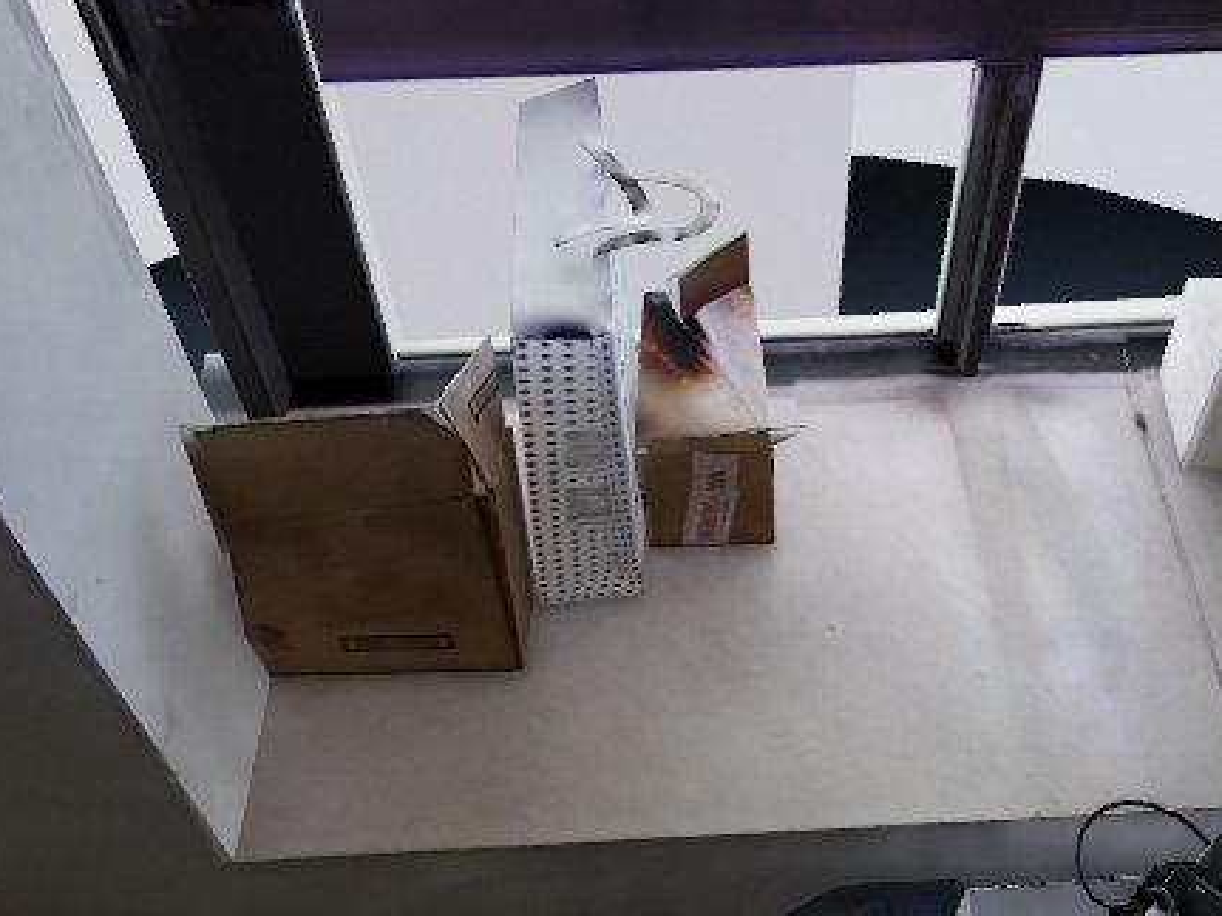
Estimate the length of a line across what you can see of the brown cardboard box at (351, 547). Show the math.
Real span ≈ 25.7 cm
Endpoints: (235, 582), (524, 497)
Span in pixels = √((524 − 235)² + (582 − 497)²) = 301 px
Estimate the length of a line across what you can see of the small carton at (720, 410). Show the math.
Real span ≈ 31.2 cm
Endpoints: (720, 244), (720, 546)
Span in pixels = 546 − 244 = 302 px
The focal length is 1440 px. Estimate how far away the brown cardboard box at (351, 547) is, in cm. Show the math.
Distance = focal length × real span ÷ span in pixels = 1440 × 25.7 ÷ 301 = 123.0 cm
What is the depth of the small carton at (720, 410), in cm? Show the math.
Distance = focal length × real span ÷ span in pixels = 1440 × 31.2 ÷ 302 = 148.8 cm
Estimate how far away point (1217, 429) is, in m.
1.517
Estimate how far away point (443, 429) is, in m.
1.122
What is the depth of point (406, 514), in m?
1.203
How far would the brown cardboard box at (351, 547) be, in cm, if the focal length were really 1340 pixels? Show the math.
Distance = focal length × real span ÷ span in pixels = 1340 × 25.7 ÷ 301 = 114.4 cm
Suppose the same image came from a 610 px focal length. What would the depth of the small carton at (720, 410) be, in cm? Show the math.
Distance = focal length × real span ÷ span in pixels = 610 × 31.2 ÷ 302 = 63.0 cm
